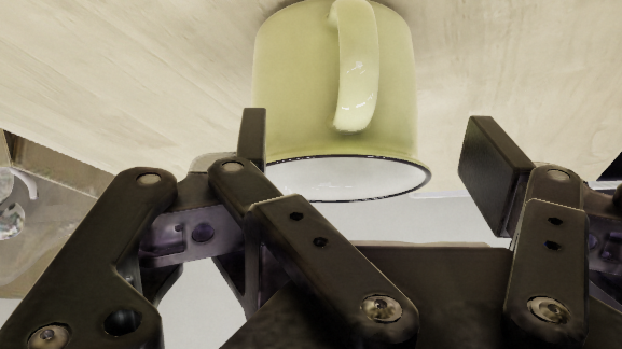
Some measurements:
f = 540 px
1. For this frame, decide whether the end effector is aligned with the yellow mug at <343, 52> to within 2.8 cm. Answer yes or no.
Yes
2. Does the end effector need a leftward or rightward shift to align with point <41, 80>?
Left
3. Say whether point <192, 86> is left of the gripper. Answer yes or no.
Yes
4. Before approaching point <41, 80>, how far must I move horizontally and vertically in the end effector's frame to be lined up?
Left: 18.6 cm, down: 4.7 cm
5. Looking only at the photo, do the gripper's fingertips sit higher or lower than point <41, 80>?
Lower
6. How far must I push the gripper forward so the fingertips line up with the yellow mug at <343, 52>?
About 4.6 cm
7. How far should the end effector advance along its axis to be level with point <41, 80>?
About 18.7 cm
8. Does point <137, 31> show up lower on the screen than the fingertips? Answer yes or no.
No
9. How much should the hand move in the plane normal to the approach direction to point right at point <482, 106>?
Right: 12.5 cm, down: 7.8 cm
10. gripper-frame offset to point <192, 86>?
Left: 8.7 cm, down: 5.4 cm, forward: 19.2 cm
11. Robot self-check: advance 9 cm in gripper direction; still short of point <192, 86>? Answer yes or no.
Yes
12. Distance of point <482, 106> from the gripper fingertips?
About 25.7 cm
